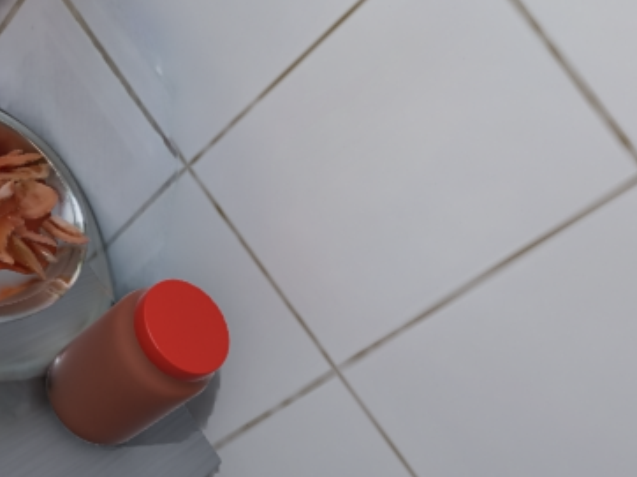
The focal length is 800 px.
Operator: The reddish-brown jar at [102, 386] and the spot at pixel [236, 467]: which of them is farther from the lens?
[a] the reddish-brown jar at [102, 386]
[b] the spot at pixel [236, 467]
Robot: [b]
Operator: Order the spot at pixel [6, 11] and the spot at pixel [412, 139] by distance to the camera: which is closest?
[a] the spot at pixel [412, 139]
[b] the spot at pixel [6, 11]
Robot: [a]
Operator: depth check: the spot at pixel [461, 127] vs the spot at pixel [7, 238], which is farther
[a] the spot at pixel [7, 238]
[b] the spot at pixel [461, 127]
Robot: [a]
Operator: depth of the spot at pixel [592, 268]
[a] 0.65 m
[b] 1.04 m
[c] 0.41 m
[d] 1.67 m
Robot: [a]
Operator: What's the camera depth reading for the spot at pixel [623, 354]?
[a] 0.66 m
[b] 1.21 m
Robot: [a]
